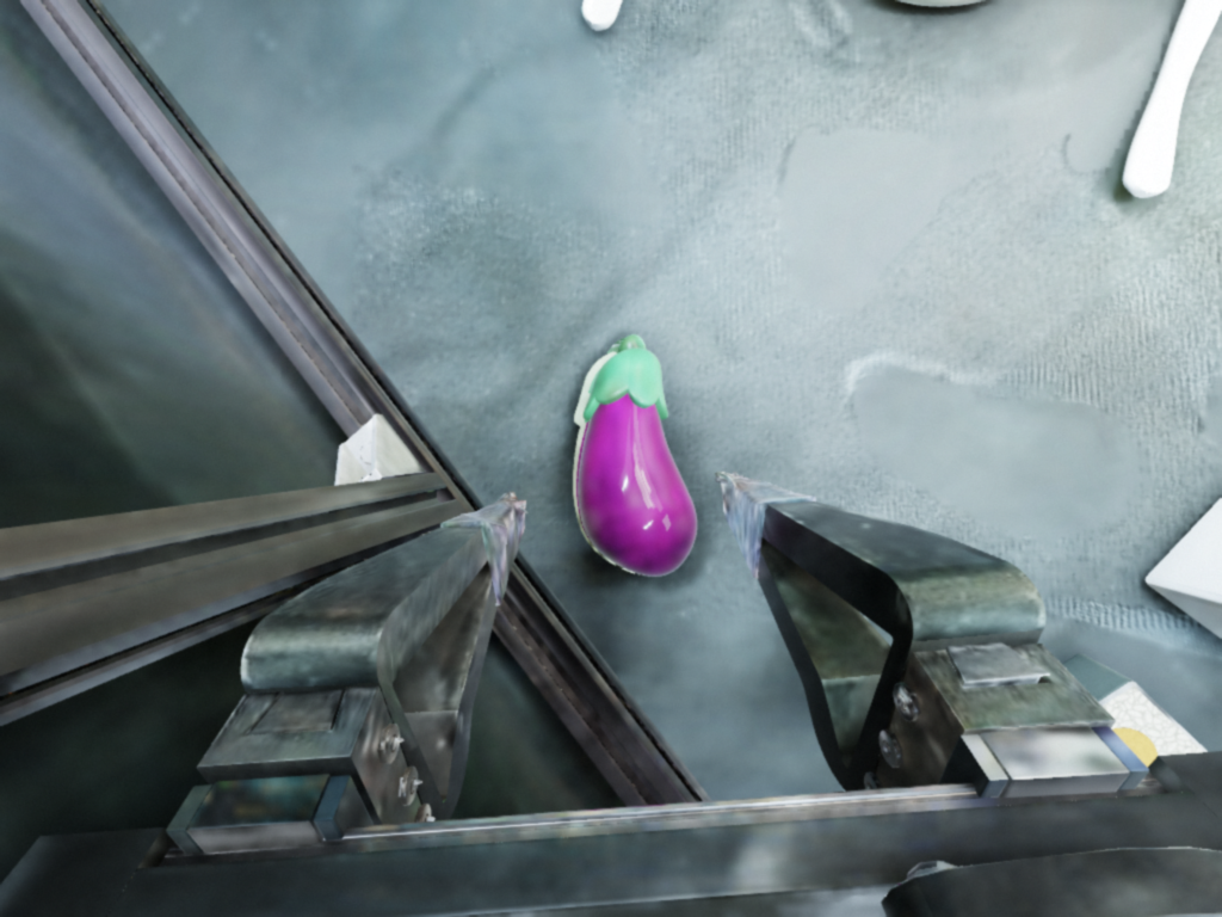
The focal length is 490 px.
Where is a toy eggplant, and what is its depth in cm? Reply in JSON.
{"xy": [652, 509], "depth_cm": 15.4}
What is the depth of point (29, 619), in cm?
6.1
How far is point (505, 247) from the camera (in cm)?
19.5
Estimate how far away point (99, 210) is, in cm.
16.5
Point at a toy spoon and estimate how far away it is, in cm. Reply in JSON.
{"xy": [1183, 54], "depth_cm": 15.9}
